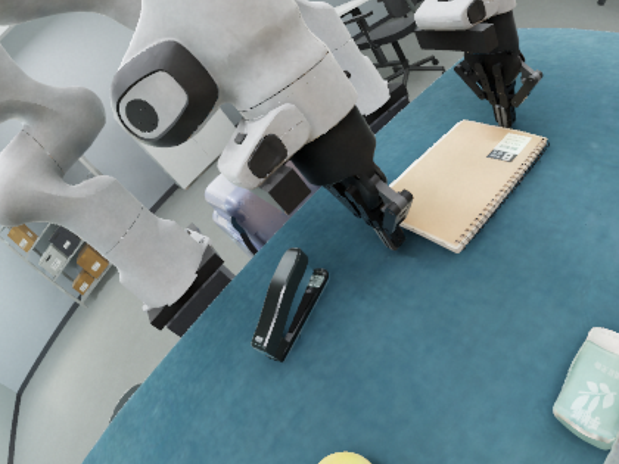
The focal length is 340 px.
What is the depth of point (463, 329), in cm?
28.1
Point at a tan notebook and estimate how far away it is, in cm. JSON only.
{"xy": [490, 171], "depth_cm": 36.0}
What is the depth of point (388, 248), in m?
0.39
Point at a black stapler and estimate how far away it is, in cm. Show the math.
Position in the image: (296, 304)
Opposite edges: (260, 351), (307, 264)
Size in pixels = √((307 − 260)² + (351 − 264)²) = 99 px
Actual size ≈ 11.1 cm
Depth = focal length × actual size / size in pixels = 340 × 11.1 / 99 = 38.1 cm
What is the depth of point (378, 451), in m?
0.25
